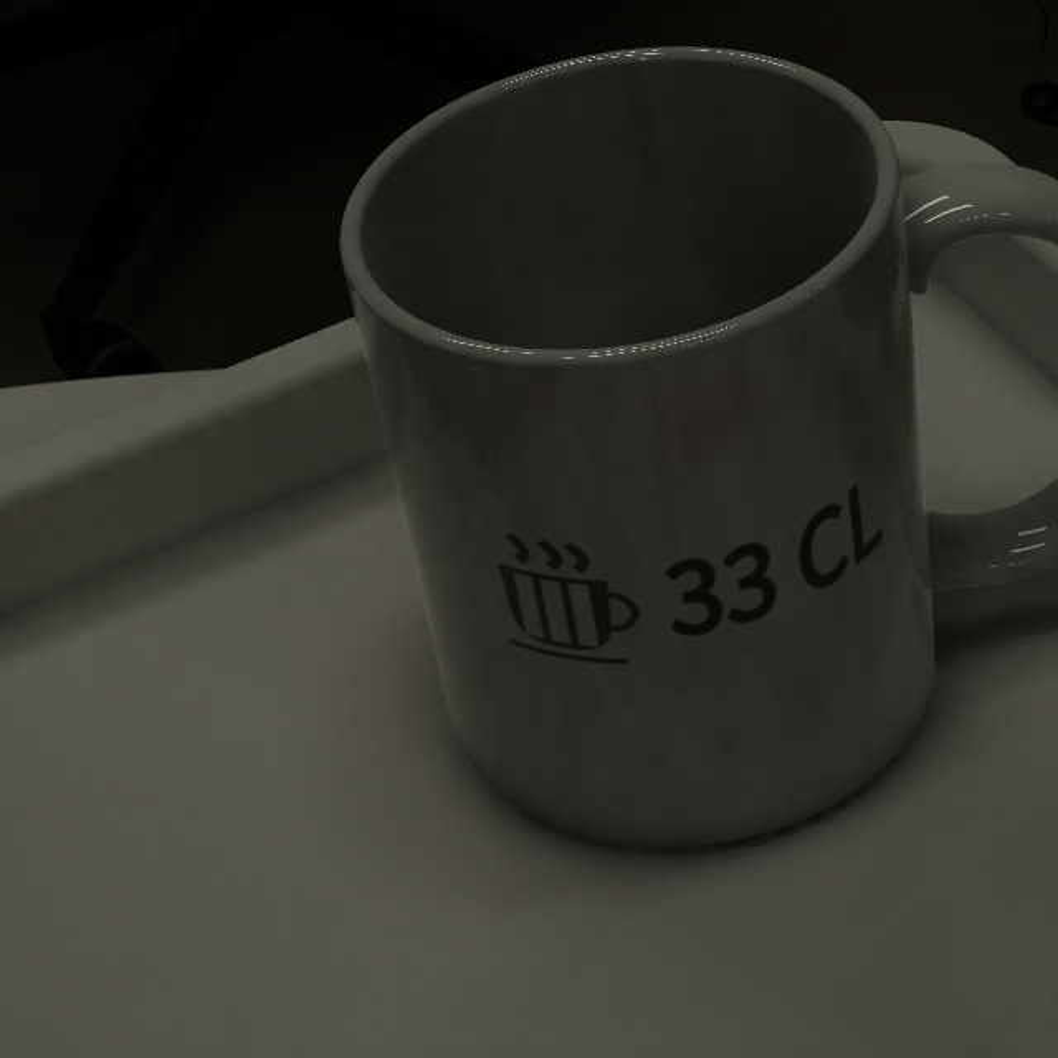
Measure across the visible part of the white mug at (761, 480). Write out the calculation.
Physical size ≈ 12.0 cm
Opposite edges: (658, 48), (838, 801)
Size in pixels = √((838 - 658)² + (801 - 48)²) = 774 px
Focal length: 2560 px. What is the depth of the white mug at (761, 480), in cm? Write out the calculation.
Depth = focal length · physical size / size in pixels = 2560 · 12.0 / 774 = 39.7 cm
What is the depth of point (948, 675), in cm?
42.1
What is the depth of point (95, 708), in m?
0.45
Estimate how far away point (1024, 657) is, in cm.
42.1
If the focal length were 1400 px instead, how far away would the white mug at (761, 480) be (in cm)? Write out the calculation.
Depth = focal length · physical size / size in pixels = 1400 · 12.0 / 774 = 21.7 cm
